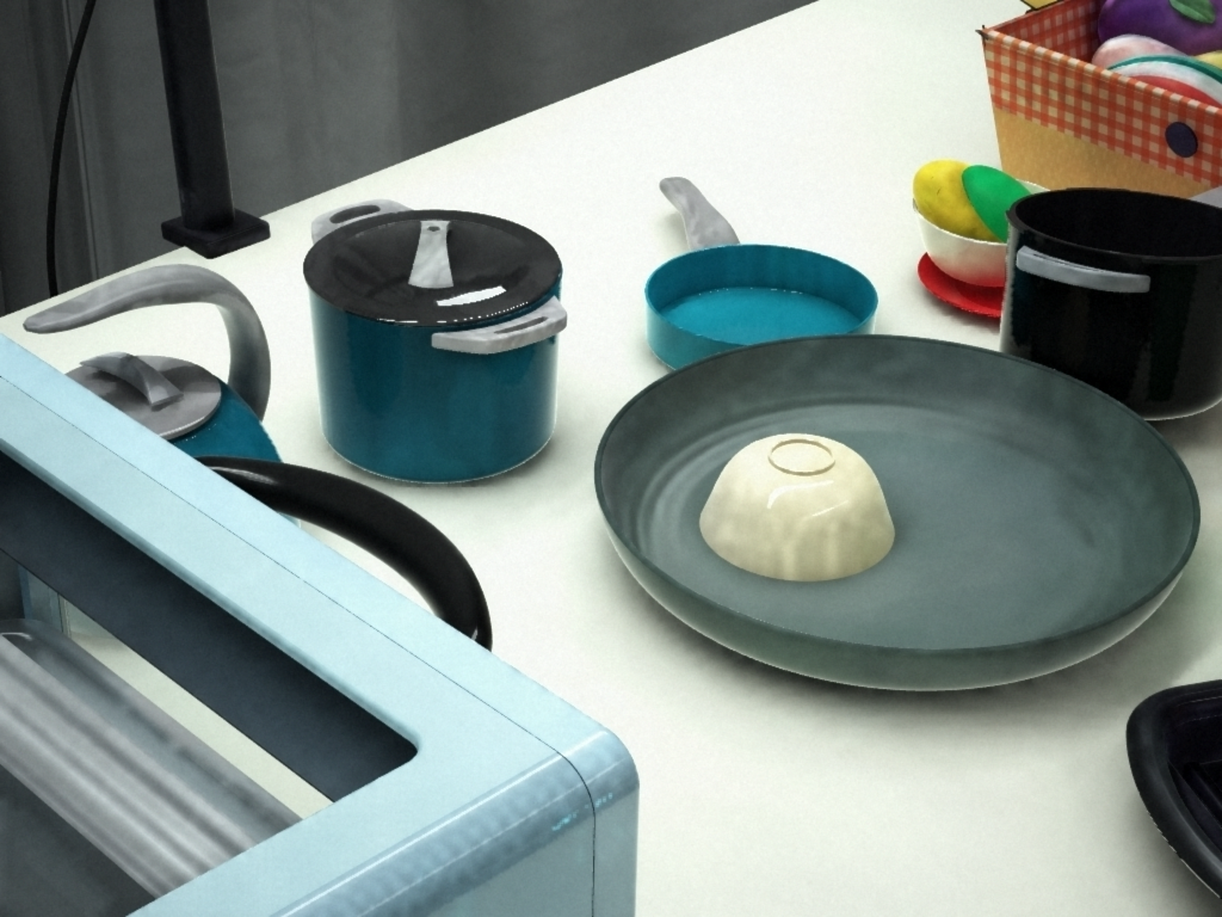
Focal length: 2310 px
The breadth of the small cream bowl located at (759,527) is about seventy-six millimetres.
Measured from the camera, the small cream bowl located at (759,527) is nine hundred forty-two millimetres away.
